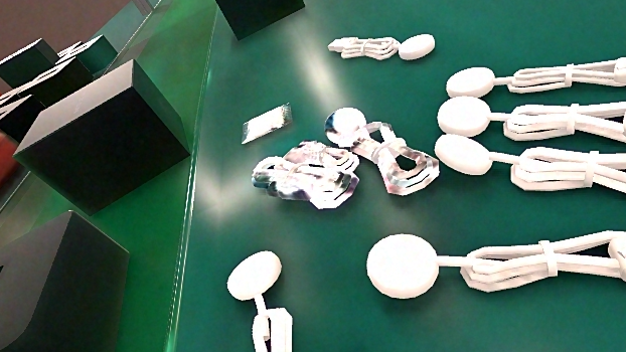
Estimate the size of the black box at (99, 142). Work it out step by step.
Physical size ≈ 13.7 cm
Opposite edges: (41, 179), (168, 101)
Apparent size = √((168 − 41)² + (179 − 101)²) = 149 px
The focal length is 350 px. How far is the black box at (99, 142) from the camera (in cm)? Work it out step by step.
Depth = focal length × physical size ÷ apparent size = 350 × 13.7 ÷ 149 = 32.2 cm
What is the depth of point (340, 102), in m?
0.272
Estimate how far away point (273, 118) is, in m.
0.281
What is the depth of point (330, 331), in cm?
14.5
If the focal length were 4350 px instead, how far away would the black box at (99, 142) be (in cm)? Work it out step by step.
Depth = focal length × physical size ÷ apparent size = 4350 × 13.7 ÷ 149 = 400.0 cm
